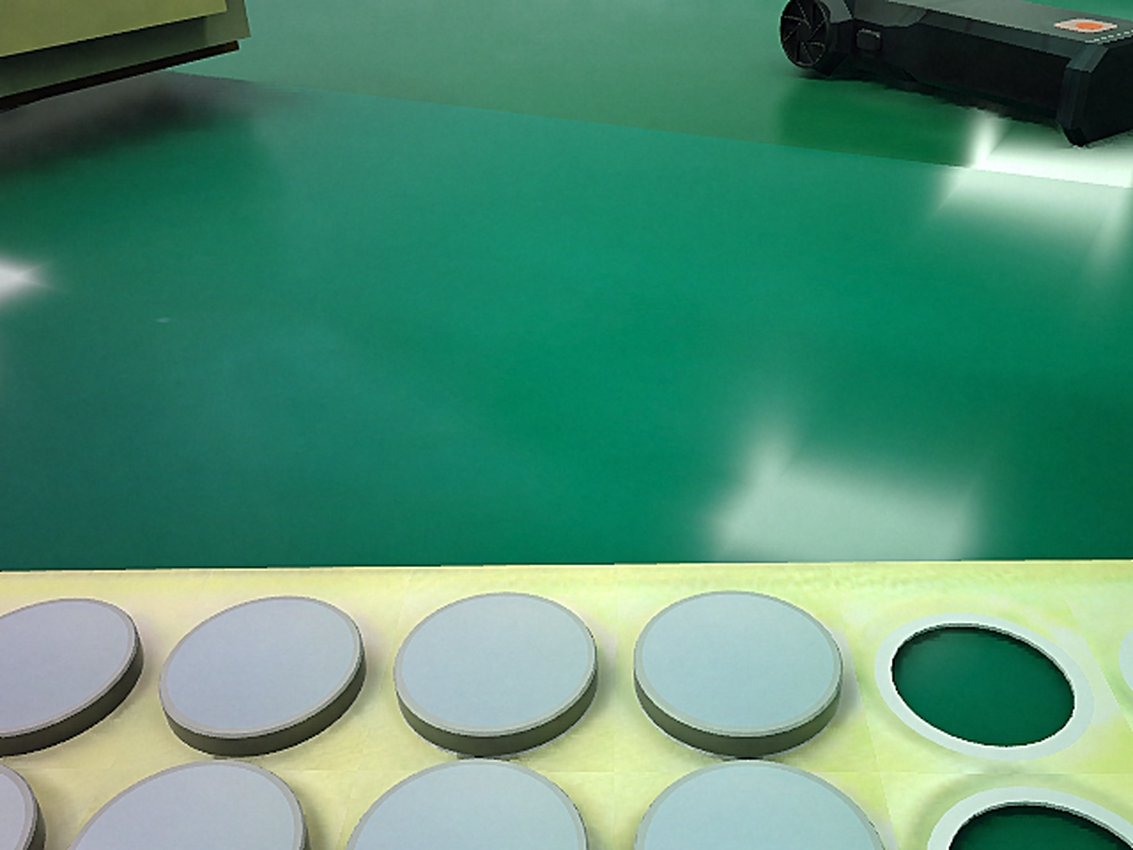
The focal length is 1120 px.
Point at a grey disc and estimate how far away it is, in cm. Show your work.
Pixel: (482, 664)
Edge pixels: (395, 685), (598, 662)
Size in pixels = √((598 - 395)² + (685 - 662)²) = 204 px
True size ≈ 2.6 cm
Distance from the camera = focal length · true size / size in pixels = 1120 · 2.6 / 204 = 14.3 cm
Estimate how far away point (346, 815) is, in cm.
13.3
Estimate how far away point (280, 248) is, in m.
0.29
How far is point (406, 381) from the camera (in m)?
0.23
